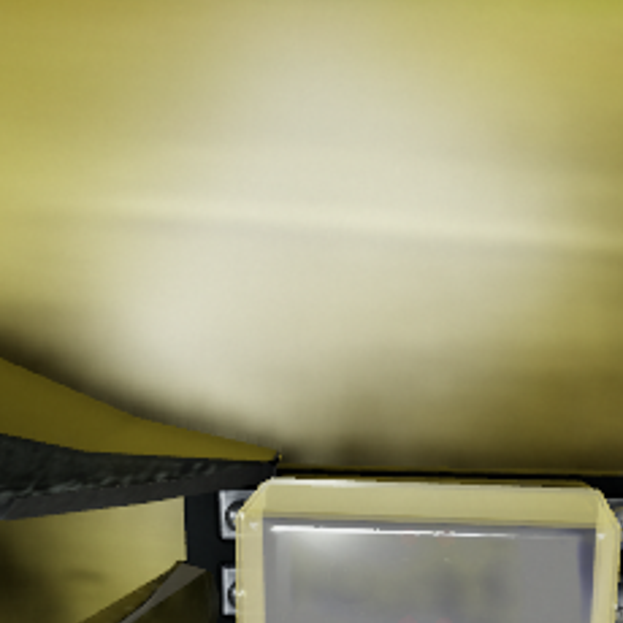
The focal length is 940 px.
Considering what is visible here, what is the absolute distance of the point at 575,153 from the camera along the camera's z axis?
182 millimetres

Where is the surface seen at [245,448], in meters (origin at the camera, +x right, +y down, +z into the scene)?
(-0.013, 0.027, 0.188)

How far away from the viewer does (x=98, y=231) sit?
0.650 feet

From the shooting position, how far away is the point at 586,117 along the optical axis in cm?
18.2

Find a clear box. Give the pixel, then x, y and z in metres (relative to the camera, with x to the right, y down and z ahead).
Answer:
[380, 556], at (0.011, 0.041, 0.154)

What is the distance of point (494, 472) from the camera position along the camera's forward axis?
0.18 m

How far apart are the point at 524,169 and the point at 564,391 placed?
44 mm

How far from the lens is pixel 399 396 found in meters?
0.19

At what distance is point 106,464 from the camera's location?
0.16 meters

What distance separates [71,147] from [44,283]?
2.7 centimetres

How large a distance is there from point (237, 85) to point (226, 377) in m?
0.06

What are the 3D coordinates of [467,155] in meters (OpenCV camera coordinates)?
(0.030, -0.029, 0.186)

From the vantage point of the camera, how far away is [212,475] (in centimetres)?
17.3

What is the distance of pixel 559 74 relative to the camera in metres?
0.18
